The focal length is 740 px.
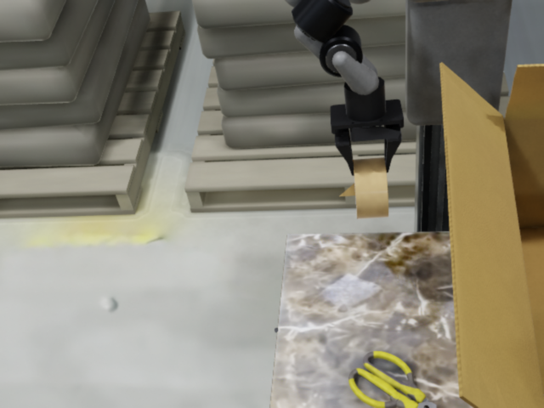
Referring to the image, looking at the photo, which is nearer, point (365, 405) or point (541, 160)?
point (365, 405)

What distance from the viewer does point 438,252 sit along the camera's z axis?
4.270 ft

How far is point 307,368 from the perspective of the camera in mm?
1171

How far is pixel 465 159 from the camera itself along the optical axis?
0.973 m

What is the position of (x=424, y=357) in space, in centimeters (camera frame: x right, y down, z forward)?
(23.9, 24.1, 116.0)

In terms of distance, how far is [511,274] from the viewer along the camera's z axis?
90.0cm

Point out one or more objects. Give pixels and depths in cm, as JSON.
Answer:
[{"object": "tan packing tape roll", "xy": [375, 176], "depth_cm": 108.7}]

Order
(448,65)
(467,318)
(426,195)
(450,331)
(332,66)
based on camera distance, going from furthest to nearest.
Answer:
(426,195), (448,65), (450,331), (332,66), (467,318)

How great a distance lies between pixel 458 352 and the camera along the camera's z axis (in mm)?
745

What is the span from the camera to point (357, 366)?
1163mm

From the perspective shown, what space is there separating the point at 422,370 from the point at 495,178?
1.084 ft

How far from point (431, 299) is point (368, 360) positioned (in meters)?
0.164

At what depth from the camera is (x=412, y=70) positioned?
1313 mm

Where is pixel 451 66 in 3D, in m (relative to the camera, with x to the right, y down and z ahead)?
(0.315, -0.241, 1.296)

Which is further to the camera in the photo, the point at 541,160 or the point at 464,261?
the point at 541,160

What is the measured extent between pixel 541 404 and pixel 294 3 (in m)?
0.578

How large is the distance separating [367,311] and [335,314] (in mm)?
54

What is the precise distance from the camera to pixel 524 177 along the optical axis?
1222mm
